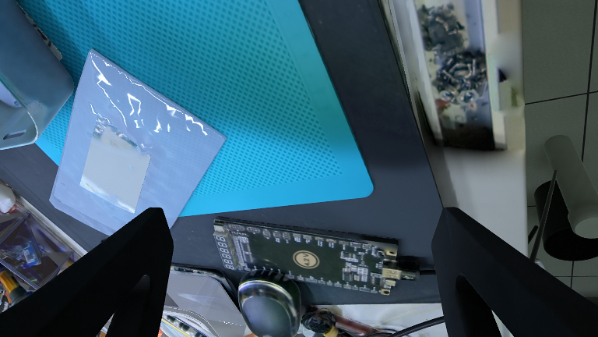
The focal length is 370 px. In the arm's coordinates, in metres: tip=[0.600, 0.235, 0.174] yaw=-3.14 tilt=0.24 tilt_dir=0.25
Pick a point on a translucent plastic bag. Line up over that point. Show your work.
Translucent plastic bag: at (137, 149)
Going straight down, the gripper lands at: (357, 33)
Gap right in the picture ≈ -0.136 m
Gap up in the picture ≈ -0.087 m
Picture right, in the arm's axes = (cos(yaw), sin(yaw)) = (cos(-3.14), sin(-3.14)) = (-1.000, -0.002)
Picture up, in the arm's axes = (-sin(yaw), cos(yaw)) = (0.002, -1.000)
Move = gap right × picture right + gap up × picture up = -0.136 × (-1.000, -0.002) + (-0.087) × (0.002, -1.000) = (0.136, 0.087) m
Target = tip + move = (0.600, 0.235) + (0.136, 0.087) = (0.736, 0.322) m
Length of the move = √(0.136² + 0.087²) = 0.161 m
Lined up already (within 0.02 m)? 0.161 ≥ 0.02, so no
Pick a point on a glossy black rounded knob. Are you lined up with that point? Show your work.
Glossy black rounded knob: at (258, 298)
Going straight down, the gripper lands at: (357, 33)
Gap right in the picture ≈ -0.057 m
Gap up in the picture ≈ -0.225 m
Picture right, in the arm's axes = (cos(yaw), sin(yaw)) = (cos(-3.14), sin(-3.14)) = (-1.000, -0.002)
Picture up, in the arm's axes = (-sin(yaw), cos(yaw)) = (0.002, -1.000)
Move = gap right × picture right + gap up × picture up = -0.057 × (-1.000, -0.002) + (-0.225) × (0.002, -1.000) = (0.057, 0.225) m
Target = tip + move = (0.600, 0.235) + (0.057, 0.225) = (0.657, 0.460) m
Length of the move = √(0.057² + 0.225²) = 0.232 m
Lined up (within 0.02 m)? 0.232 ≥ 0.02, so no
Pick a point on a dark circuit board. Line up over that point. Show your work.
Dark circuit board: at (382, 271)
Going straight down, the gripper lands at: (357, 33)
Gap right in the picture ≈ 0.038 m
Gap up in the picture ≈ -0.170 m
Picture right, in the arm's axes = (cos(yaw), sin(yaw)) = (cos(-3.14), sin(-3.14)) = (-1.000, -0.002)
Picture up, in the arm's axes = (-sin(yaw), cos(yaw)) = (0.002, -1.000)
Move = gap right × picture right + gap up × picture up = 0.038 × (-1.000, -0.002) + (-0.170) × (0.002, -1.000) = (-0.038, 0.170) m
Target = tip + move = (0.600, 0.235) + (-0.038, 0.170) = (0.562, 0.405) m
Length of the move = √((-0.038)² + 0.170²) = 0.174 m
Lined up already (within 0.02 m)? 0.174 ≥ 0.02, so no
